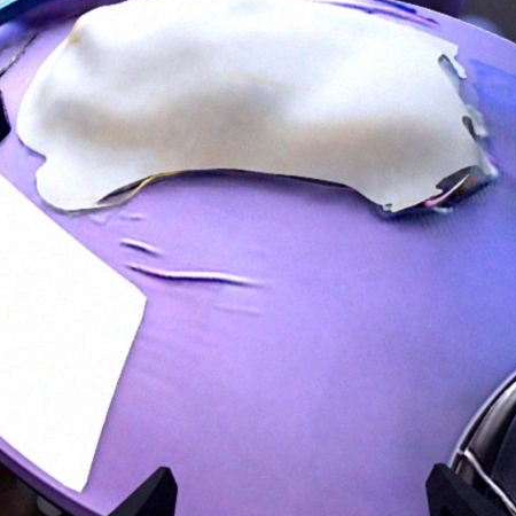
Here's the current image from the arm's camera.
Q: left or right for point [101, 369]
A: left
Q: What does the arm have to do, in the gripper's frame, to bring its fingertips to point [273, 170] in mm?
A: left: 22, then up: 76, then forward: 255
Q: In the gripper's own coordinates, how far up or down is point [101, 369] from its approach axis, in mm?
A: down: 82
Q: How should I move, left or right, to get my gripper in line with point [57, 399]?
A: left
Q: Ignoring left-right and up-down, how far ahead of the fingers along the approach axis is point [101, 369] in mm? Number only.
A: 147
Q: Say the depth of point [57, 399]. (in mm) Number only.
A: 243
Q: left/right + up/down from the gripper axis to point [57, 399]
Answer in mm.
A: left: 229, then down: 111
